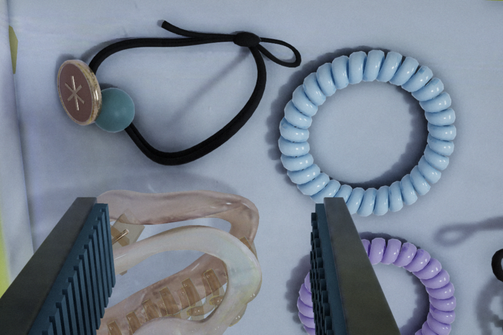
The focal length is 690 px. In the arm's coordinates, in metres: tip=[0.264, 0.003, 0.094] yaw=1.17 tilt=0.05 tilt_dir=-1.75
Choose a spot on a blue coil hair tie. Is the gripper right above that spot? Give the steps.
Blue coil hair tie: pixel (369, 201)
Spot straight below the gripper: (235, 140)
Gap right in the picture ~ 0.045 m
Gap up in the picture ~ -0.017 m
Picture right, in the arm's axes = (cos(yaw), sin(yaw)) = (cos(1.17), sin(1.17)) = (0.390, 0.921)
Picture up, in the arm's axes = (-sin(yaw), cos(yaw)) = (-0.921, 0.390)
Move = gap right * picture right + gap up * picture up = 0.045 * (0.390, 0.921) + (-0.017) * (-0.921, 0.390) = (0.033, 0.035) m
New position = tip + move = (0.264, 0.003) + (0.033, 0.035) = (0.297, 0.038) m
Length of the move = sqrt(0.033**2 + 0.035**2) = 0.048 m
Lined up (within 0.02 m)? 0.048 >= 0.02, so no
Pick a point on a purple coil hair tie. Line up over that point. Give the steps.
Purple coil hair tie: pixel (442, 286)
Spot straight below the gripper: (235, 140)
Gap right in the picture ~ 0.072 m
Gap up in the picture ~ -0.049 m
Picture right, in the arm's axes = (cos(yaw), sin(yaw)) = (cos(1.17), sin(1.17)) = (0.390, 0.921)
Picture up, in the arm's axes = (-sin(yaw), cos(yaw)) = (-0.921, 0.390)
Move = gap right * picture right + gap up * picture up = 0.072 * (0.390, 0.921) + (-0.049) * (-0.921, 0.390) = (0.073, 0.047) m
New position = tip + move = (0.264, 0.003) + (0.073, 0.047) = (0.337, 0.050) m
Length of the move = sqrt(0.073**2 + 0.047**2) = 0.087 m
Lined up before the move (within 0.02 m)? 0.087 >= 0.02, so no
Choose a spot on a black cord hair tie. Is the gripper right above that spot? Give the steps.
Black cord hair tie: pixel (87, 100)
Spot straight below the gripper: (235, 140)
Gap right in the picture ~ -0.043 m
Gap up in the picture ~ 0.018 m
Picture right, in the arm's axes = (cos(yaw), sin(yaw)) = (cos(1.17), sin(1.17)) = (0.390, 0.921)
Picture up, in the arm's axes = (-sin(yaw), cos(yaw)) = (-0.921, 0.390)
Move = gap right * picture right + gap up * picture up = -0.043 * (0.390, 0.921) + 0.018 * (-0.921, 0.390) = (-0.033, -0.033) m
New position = tip + move = (0.264, 0.003) + (-0.033, -0.033) = (0.231, -0.030) m
Length of the move = sqrt((-0.033)**2 + (-0.033)**2) = 0.047 m
Lined up (within 0.02 m)? 0.047 >= 0.02, so no
